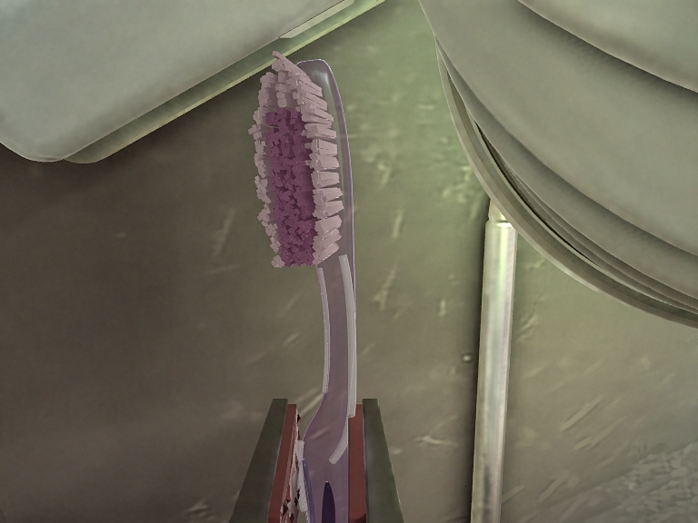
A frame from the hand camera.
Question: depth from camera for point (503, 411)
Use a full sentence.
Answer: The depth of point (503, 411) is 19.8 centimeters.

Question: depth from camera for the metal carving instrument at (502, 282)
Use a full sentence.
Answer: The depth of the metal carving instrument at (502, 282) is 18.8 centimeters.

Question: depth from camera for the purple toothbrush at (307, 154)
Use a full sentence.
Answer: The depth of the purple toothbrush at (307, 154) is 14.3 centimeters.

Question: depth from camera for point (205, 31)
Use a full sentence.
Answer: The depth of point (205, 31) is 13.2 centimeters.

